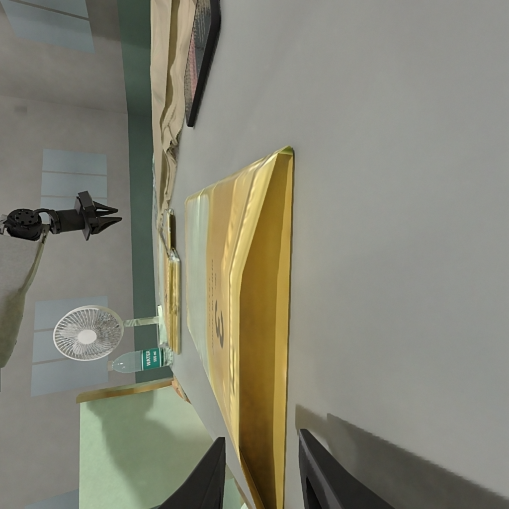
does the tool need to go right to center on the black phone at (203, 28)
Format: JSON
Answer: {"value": false}
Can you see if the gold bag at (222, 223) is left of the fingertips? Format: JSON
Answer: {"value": true}
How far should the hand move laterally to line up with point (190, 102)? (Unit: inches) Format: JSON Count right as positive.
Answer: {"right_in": -3.6}
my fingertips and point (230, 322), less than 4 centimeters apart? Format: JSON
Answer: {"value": false}
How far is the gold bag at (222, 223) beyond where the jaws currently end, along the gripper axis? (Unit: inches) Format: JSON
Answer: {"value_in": 4.6}
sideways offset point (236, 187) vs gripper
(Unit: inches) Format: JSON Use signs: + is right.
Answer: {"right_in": -0.6}
